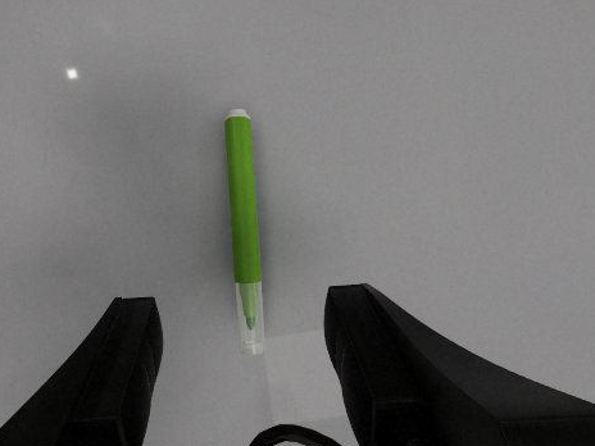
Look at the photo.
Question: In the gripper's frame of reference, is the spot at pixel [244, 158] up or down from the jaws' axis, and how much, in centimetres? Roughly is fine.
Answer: Up by 3 cm.

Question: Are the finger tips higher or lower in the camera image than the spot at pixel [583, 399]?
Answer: Higher.

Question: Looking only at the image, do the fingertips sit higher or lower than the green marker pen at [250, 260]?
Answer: Lower.

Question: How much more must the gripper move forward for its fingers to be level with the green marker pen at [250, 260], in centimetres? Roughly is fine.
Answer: 8 cm.

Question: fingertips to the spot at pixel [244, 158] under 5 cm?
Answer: No.

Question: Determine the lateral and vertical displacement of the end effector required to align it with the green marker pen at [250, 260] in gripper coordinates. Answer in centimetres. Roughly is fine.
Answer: Right by 1 cm, down by 2 cm.

